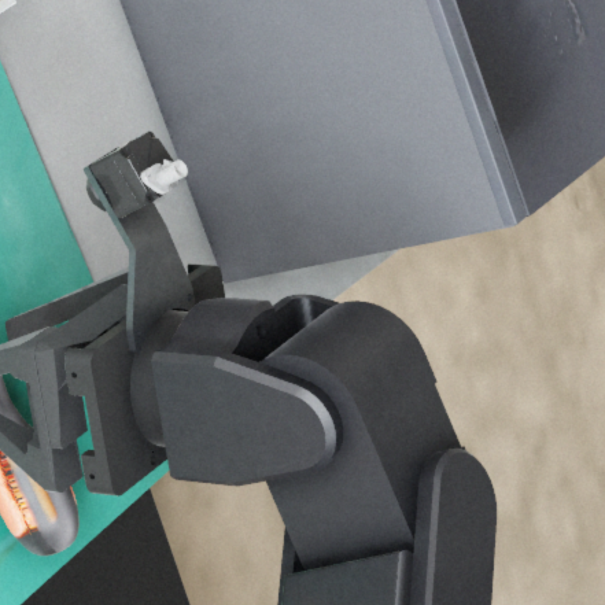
What depth does the camera see the spot at pixel (309, 29) at?
a: 1.46 m
b: 2.27 m
a
What depth does the camera see the spot at pixel (229, 438) at?
a: 0.88 m
b: 1.26 m
b
What depth does the camera see the spot at pixel (98, 218) at?
a: 9.31 m
b: 5.03 m
c: 2.72 m
d: 1.47 m
d
What depth does the camera see the spot at pixel (408, 146) at?
a: 0.18 m
b: 0.72 m
c: 1.45 m
d: 0.36 m
c
What depth does the camera see the spot at pixel (172, 421) at?
a: 2.13 m
b: 3.59 m
c: 1.27 m
d: 0.75 m
c
What depth does the camera see the spot at pixel (564, 43) at?
a: 1.50 m
b: 2.58 m
a
What depth would a depth sensor at the camera report for the spot at pixel (306, 207)?
a: 0.53 m
b: 0.31 m
c: 0.89 m
d: 1.50 m
d
How far are the spot at pixel (98, 218) and the spot at pixel (309, 29) from each other?
a: 0.28 m
b: 0.58 m
c: 0.13 m
c
